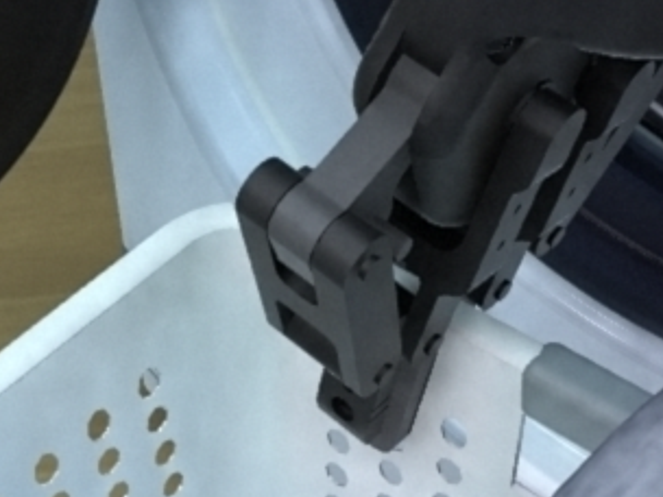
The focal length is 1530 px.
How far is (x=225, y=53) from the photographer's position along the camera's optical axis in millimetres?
642

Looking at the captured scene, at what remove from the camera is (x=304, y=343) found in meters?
0.294

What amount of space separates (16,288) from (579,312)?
47.7 cm

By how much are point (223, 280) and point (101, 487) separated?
55 millimetres

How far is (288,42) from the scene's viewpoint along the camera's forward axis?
61.5 centimetres

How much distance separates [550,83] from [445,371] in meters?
0.077

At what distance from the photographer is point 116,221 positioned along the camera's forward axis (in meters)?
1.025

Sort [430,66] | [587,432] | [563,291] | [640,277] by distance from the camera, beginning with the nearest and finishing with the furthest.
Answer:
[430,66]
[587,432]
[640,277]
[563,291]

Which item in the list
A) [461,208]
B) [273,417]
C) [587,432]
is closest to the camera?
[461,208]

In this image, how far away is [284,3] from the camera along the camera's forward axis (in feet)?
1.976

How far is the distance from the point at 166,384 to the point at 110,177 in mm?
716

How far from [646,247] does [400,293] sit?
312 mm

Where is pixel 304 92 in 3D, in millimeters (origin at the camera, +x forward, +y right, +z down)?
(629, -11, -64)

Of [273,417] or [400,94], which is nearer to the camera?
[400,94]

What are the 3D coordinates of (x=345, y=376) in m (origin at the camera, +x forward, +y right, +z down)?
(0.289, 0.003, 0.024)

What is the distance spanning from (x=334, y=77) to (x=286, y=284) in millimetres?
350

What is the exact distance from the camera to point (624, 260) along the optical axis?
578 millimetres

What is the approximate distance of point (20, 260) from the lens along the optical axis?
39.40 inches

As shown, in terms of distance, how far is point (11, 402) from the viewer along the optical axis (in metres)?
0.311

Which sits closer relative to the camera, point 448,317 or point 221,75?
point 448,317

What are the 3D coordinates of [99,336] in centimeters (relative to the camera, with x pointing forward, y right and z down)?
(32.4, -5.0, 1.9)

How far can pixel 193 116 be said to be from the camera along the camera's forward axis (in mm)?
655

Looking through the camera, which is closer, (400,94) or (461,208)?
(400,94)
